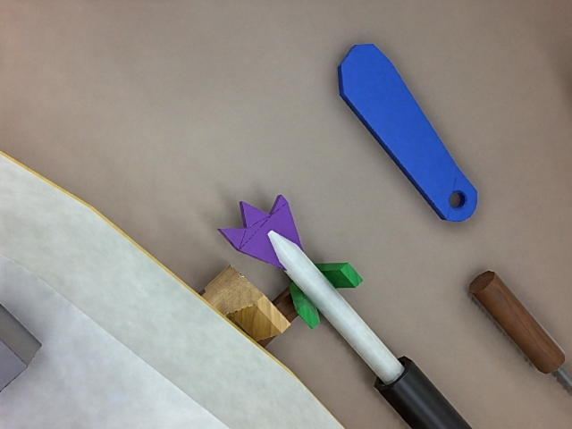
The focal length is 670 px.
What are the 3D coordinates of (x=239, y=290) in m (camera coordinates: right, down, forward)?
(-0.020, 0.033, 0.289)

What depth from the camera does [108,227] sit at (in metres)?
0.236

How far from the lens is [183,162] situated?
13.48 inches

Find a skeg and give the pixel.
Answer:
(394, 117)

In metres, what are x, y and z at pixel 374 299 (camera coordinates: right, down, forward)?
(0.049, 0.047, 0.369)

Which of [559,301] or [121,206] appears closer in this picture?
[121,206]

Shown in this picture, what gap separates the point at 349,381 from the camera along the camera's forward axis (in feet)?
1.206

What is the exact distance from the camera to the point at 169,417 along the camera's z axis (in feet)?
0.671

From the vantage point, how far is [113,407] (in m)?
0.201

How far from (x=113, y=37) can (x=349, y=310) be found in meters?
0.179

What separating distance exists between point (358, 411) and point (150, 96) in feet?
0.667

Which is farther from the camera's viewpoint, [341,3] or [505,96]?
[505,96]

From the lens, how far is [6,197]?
0.213m

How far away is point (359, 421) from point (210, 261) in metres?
0.123

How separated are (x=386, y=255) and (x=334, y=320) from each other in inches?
2.35

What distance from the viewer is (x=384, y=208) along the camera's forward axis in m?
0.367

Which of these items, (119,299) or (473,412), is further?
(473,412)

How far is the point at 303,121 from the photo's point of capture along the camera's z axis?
355 mm
